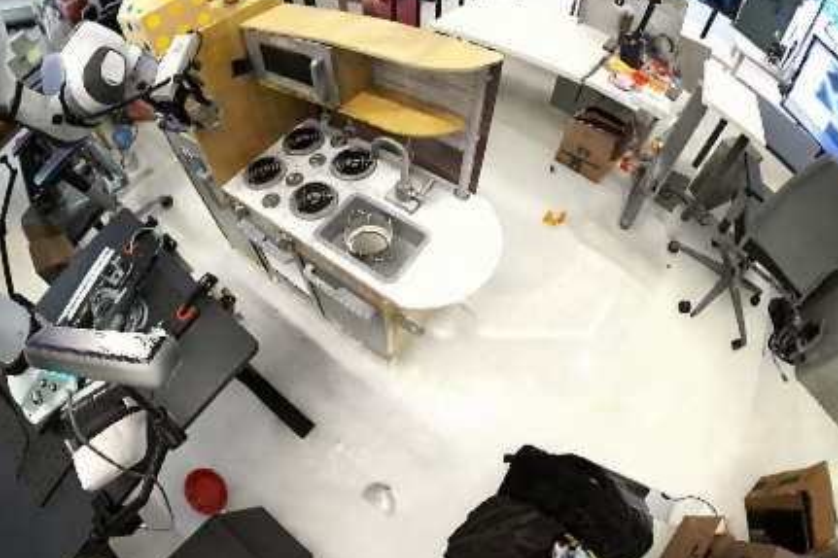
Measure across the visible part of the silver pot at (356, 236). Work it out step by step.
Real size ≈ 13.2 cm
Opposite edges: (342, 235), (392, 240)
Size in pixels = √((392 - 342)² + (240 - 235)²) = 50 px
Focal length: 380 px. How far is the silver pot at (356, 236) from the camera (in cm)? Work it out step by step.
Depth = focal length × real size / size in pixels = 380 × 13.2 / 50 = 100.3 cm
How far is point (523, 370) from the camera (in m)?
1.300
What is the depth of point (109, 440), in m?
0.443
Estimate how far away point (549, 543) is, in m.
0.692
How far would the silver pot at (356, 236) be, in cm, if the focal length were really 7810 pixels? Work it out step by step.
Depth = focal length × real size / size in pixels = 7810 × 13.2 / 50 = 2061.8 cm
